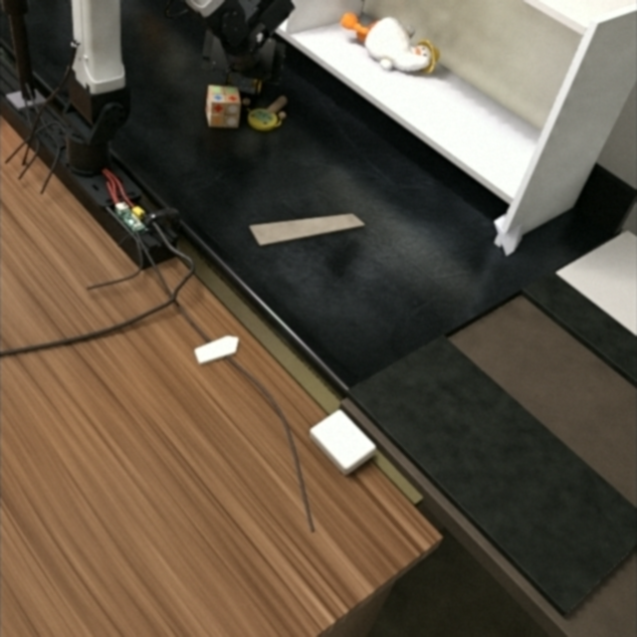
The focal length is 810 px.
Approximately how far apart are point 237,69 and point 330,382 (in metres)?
0.596

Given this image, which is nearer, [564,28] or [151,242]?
[151,242]

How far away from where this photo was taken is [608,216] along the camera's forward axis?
1361mm

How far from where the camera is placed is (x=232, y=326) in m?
1.124

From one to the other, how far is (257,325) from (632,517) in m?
0.538

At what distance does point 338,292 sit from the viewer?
1.159m

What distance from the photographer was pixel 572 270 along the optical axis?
4.226ft

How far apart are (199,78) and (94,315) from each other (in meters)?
0.595

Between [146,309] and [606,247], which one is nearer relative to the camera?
[146,309]

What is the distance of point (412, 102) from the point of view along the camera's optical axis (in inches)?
54.43

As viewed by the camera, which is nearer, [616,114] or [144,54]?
[616,114]

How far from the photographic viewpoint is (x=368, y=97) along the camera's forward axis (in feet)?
4.534

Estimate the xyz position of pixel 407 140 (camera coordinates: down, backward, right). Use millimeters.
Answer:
(-321, -1464, 161)

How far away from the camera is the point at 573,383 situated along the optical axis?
113.0 cm

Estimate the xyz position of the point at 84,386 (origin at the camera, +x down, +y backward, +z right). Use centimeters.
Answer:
(8.5, -101.3, -29.3)

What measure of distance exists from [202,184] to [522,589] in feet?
2.478

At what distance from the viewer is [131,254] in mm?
1172

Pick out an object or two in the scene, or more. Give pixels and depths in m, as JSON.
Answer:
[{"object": "white square box", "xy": [338, 445], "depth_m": 0.990}, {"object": "beige flat strip", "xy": [279, 236], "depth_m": 1.215}, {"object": "yellow rattle drum", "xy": [269, 119], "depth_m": 1.416}, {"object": "wooden puzzle cube", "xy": [217, 106], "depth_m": 1.362}, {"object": "white plush duck", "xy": [388, 38], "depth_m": 1.416}]
